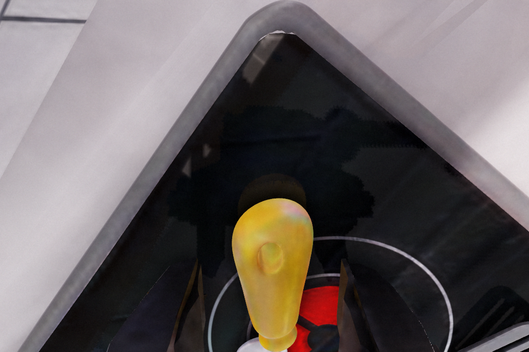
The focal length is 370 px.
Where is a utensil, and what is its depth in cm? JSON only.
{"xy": [257, 248], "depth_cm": 10.3}
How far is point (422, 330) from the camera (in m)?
0.084
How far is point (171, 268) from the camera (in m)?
0.108
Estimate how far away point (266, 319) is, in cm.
11.6
